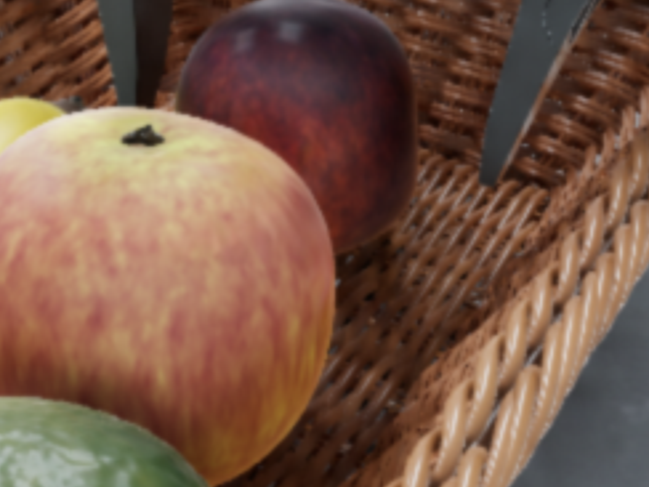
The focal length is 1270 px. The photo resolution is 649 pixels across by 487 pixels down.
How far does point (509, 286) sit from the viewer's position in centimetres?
29.0

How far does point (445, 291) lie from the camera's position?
0.31 metres

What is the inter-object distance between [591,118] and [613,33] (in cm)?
2.3

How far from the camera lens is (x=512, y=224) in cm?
33.7

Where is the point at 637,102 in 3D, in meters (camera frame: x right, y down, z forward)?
(0.081, -0.037, 0.335)

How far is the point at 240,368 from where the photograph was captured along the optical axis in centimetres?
22.0

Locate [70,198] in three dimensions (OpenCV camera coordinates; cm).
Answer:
(-4.4, -0.8, 21.5)

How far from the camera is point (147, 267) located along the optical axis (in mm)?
210

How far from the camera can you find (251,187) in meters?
0.22

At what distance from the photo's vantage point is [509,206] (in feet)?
1.12

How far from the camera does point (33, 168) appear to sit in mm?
222

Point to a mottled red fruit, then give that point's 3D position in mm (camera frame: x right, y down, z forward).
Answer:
[208,320], at (-20, 13, 213)
